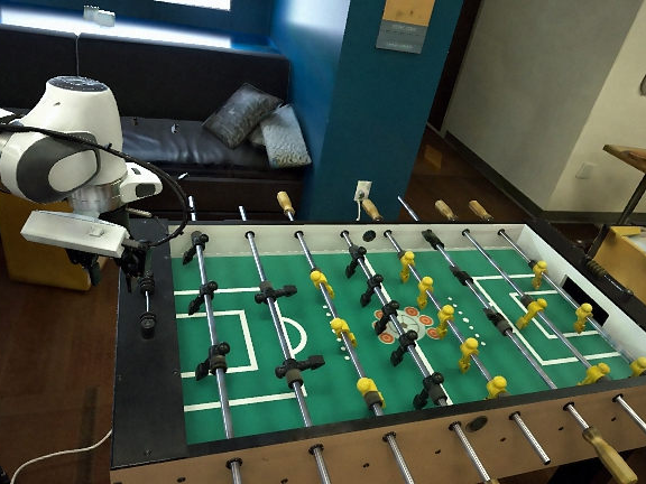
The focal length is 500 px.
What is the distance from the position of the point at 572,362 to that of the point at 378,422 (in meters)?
0.709

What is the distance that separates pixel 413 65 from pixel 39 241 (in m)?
2.050

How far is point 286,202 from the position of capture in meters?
1.642

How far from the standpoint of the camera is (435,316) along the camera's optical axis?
1.426m

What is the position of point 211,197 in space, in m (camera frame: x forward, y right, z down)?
(2.656, -0.586, -0.233)

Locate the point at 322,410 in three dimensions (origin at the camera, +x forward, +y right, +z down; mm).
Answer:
(1087, -1, 364)

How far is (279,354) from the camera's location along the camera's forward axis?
1.201 m

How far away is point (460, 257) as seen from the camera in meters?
1.723

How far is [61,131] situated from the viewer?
61.2cm

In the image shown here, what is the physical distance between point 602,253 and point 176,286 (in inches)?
68.35

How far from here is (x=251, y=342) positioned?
121.9cm

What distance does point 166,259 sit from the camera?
1243mm

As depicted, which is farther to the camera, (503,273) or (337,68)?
(337,68)

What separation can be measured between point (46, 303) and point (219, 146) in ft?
3.770

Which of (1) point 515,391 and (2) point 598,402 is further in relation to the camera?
(1) point 515,391

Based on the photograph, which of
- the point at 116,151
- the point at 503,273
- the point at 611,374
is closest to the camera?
the point at 116,151

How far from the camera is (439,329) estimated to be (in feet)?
4.359
